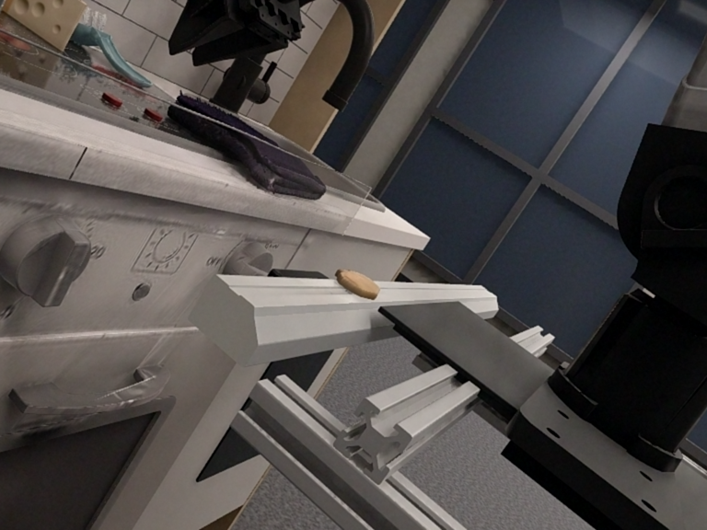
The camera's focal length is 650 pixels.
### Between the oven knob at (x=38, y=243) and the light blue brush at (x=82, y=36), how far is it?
28.5 centimetres

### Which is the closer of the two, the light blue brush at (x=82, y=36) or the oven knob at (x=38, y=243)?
the oven knob

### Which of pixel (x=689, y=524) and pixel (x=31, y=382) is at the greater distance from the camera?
pixel (x=31, y=382)

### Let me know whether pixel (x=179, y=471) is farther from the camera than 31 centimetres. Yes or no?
yes

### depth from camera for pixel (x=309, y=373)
76.9 centimetres

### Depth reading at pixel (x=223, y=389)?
60.2 centimetres

